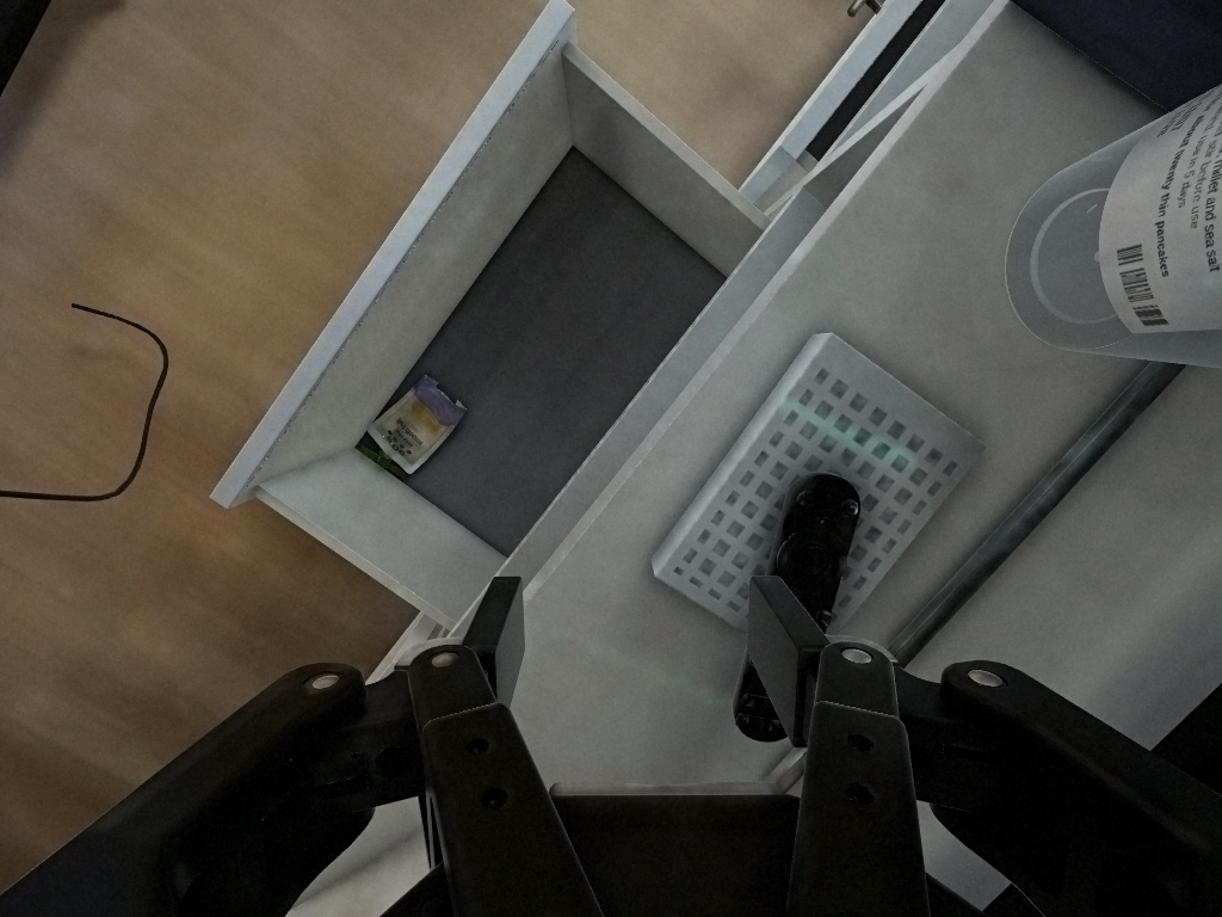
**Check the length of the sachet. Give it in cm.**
It's 12.8cm long.

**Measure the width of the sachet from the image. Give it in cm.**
7.7cm

